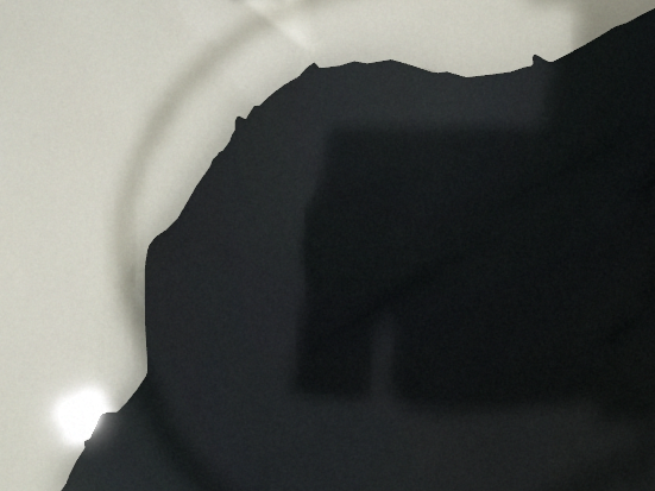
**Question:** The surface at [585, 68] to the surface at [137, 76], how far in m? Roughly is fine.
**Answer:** Approximately 0.15 m

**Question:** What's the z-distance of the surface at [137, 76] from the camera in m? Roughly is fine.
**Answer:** Approximately 0.27 m

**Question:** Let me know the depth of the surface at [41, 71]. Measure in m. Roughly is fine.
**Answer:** Approximately 0.27 m

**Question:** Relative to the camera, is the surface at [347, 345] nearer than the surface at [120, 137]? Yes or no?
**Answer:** Yes

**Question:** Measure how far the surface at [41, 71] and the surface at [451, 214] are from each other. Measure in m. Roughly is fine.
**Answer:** Approximately 0.15 m

